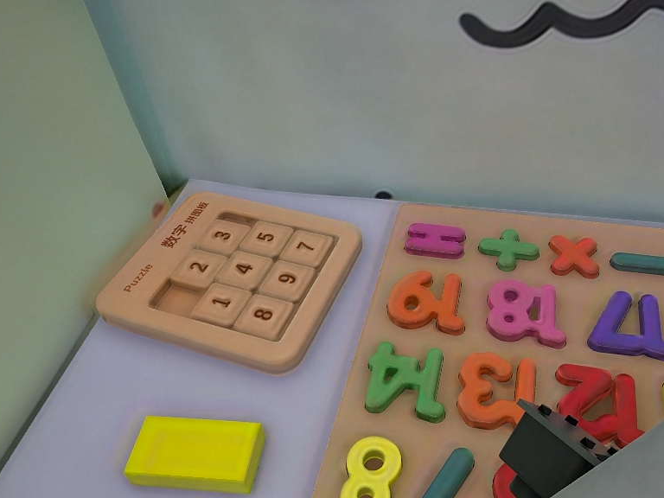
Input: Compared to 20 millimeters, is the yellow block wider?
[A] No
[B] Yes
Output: [B] Yes
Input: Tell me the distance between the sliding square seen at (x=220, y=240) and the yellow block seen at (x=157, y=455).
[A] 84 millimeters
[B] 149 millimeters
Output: [B] 149 millimeters
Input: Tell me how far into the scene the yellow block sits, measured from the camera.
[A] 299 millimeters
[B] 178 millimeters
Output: [A] 299 millimeters
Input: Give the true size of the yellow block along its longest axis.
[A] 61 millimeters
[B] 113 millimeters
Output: [A] 61 millimeters
